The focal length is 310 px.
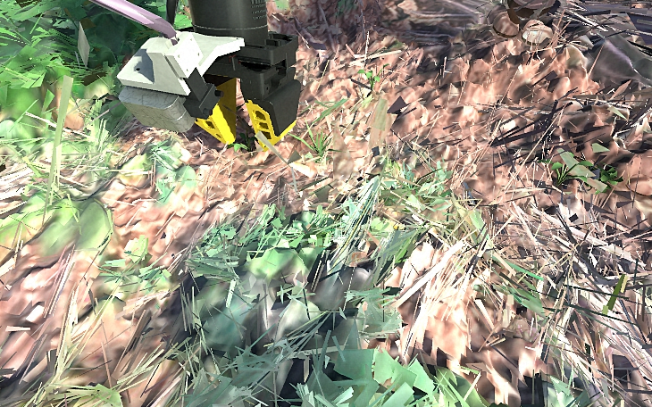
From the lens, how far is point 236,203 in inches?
12.08

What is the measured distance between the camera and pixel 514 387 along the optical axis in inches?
7.64

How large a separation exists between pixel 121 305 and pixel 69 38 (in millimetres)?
294

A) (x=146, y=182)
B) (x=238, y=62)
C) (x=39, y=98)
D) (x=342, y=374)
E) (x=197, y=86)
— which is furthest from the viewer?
(x=39, y=98)

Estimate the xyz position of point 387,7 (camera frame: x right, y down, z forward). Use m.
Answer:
(0.089, -0.280, 0.446)

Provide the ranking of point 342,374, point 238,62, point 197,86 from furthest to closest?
1. point 238,62
2. point 197,86
3. point 342,374

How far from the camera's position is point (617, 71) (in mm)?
322

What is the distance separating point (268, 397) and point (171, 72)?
0.647 ft

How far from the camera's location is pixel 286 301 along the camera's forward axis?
0.662 ft

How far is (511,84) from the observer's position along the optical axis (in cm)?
33.9

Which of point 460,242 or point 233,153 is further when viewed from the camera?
point 233,153

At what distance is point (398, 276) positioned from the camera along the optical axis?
0.749 ft

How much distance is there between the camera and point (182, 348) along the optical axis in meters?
0.217

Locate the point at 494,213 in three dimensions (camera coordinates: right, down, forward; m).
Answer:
(0.154, 0.010, 0.276)

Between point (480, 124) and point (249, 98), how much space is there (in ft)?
0.841

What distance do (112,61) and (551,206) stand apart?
1.635 feet

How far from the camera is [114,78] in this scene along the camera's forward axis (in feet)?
1.260

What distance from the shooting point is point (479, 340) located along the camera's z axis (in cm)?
22.0

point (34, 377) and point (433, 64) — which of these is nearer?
point (34, 377)

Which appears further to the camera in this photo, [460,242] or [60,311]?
[60,311]

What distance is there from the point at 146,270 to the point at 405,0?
47.7cm

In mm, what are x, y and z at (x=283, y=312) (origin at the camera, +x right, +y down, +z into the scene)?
(-26, 69, 191)

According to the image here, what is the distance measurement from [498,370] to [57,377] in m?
0.288
